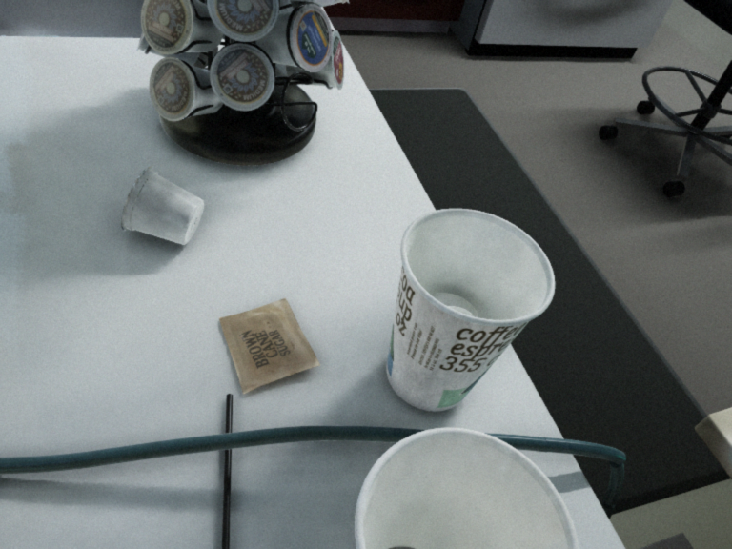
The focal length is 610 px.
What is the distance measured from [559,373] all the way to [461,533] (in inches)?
52.12

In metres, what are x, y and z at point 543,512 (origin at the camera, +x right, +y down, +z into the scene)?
(0.075, 0.100, 0.256)

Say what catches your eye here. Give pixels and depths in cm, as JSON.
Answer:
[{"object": "tipped pod", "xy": [179, 208], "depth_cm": 43.4}, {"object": "coffee cup", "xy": [434, 240], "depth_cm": 37.5}, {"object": "brown sugar packet", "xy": [270, 333], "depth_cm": 41.2}, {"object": "teal cable", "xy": [213, 442], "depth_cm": 33.0}]

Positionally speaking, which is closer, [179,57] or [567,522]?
[567,522]

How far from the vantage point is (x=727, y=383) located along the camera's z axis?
1647mm

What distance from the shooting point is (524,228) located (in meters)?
1.919

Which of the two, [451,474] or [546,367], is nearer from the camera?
[451,474]

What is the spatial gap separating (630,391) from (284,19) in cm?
140.0

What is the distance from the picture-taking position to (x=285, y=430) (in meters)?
0.338

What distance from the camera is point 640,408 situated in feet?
4.978

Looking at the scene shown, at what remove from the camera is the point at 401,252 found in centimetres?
33.1

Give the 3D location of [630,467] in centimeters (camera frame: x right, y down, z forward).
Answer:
(60.9, 44.4, 139.6)

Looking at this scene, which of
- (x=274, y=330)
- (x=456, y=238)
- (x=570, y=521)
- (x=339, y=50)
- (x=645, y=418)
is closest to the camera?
(x=570, y=521)

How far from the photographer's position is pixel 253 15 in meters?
0.431

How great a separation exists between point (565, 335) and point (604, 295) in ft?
0.754

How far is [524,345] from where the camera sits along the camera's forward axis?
158.9cm

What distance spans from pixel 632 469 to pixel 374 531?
1.295 meters

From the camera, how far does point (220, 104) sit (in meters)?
0.524
